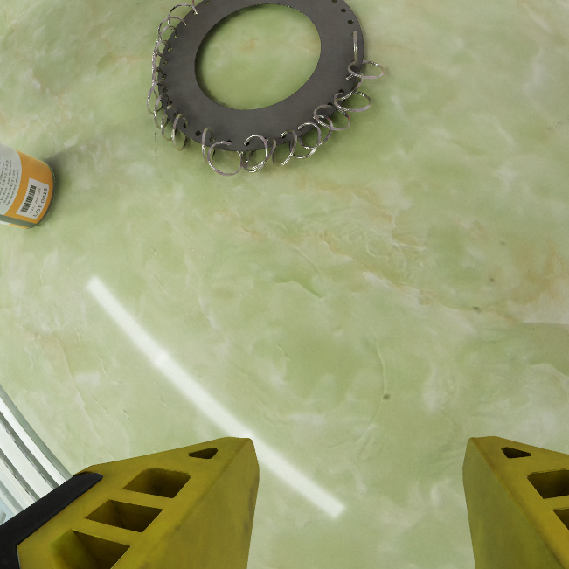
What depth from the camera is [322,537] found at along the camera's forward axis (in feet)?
0.768

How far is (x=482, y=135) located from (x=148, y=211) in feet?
0.702

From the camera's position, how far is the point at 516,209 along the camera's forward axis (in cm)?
21.8

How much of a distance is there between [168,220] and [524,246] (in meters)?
0.217

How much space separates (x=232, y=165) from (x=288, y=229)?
0.178ft

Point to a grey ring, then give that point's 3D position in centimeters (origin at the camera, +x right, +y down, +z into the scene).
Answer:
(314, 91), at (1.4, -11.7, 24.1)

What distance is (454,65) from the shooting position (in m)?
0.229

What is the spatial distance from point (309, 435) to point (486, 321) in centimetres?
12.2

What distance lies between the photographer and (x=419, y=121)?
0.232 m

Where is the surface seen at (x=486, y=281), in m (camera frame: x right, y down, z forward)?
(0.113, -0.001, 0.221)

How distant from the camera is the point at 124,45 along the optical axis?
0.912 ft

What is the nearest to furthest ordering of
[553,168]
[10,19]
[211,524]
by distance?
[211,524]
[553,168]
[10,19]

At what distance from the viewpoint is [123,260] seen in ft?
0.873

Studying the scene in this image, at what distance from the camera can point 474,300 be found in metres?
0.222

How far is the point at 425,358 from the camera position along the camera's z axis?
22.6 cm

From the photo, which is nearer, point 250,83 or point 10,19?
point 250,83

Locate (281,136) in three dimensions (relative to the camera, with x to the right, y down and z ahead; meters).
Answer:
(-0.004, -0.087, 0.243)

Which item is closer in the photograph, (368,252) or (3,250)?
(368,252)
